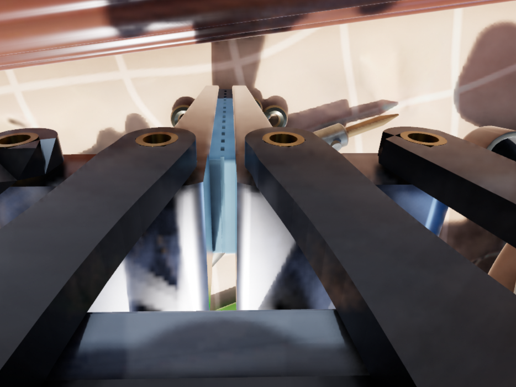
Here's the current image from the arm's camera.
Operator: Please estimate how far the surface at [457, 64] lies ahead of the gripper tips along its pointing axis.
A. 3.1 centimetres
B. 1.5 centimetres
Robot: B
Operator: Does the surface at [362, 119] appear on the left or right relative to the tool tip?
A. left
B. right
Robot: B
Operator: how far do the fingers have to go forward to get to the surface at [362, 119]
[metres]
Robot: 0.015 metres
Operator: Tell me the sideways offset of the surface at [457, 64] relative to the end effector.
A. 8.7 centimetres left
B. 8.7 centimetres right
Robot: B
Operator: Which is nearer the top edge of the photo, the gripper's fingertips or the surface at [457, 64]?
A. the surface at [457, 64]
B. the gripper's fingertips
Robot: A
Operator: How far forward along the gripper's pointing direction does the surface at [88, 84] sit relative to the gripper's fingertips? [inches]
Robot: 0.5 inches
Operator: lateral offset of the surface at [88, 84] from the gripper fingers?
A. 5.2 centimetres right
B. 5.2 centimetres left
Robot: B
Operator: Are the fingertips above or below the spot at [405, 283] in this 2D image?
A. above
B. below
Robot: A
